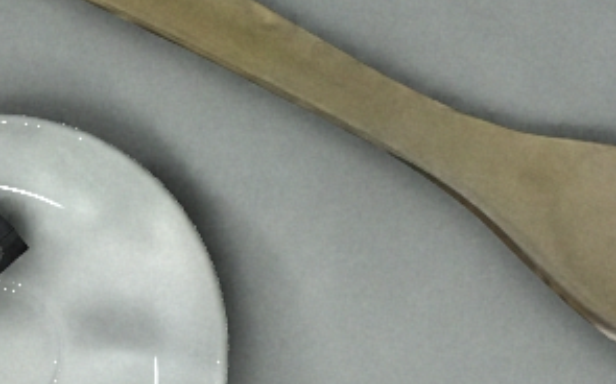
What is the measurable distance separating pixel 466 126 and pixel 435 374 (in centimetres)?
6.9

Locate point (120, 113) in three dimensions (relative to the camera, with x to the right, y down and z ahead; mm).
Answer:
(-53, -22, 277)

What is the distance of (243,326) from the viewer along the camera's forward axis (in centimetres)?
27.1

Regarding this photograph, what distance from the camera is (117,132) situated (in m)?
0.276

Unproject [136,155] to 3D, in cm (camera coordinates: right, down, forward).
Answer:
(-4.8, -1.0, 27.6)

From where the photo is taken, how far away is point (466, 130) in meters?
0.280

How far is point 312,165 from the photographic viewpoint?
0.281m

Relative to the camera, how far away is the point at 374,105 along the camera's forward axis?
0.912 ft

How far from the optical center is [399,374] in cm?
27.5

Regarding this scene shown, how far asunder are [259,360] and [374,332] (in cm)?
3.2

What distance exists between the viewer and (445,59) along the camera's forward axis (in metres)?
0.292

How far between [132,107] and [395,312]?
0.305ft

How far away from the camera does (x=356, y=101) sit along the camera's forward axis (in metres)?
0.277

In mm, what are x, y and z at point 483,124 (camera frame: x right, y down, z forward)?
(49, -19, 281)

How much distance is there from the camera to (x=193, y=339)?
0.834 feet
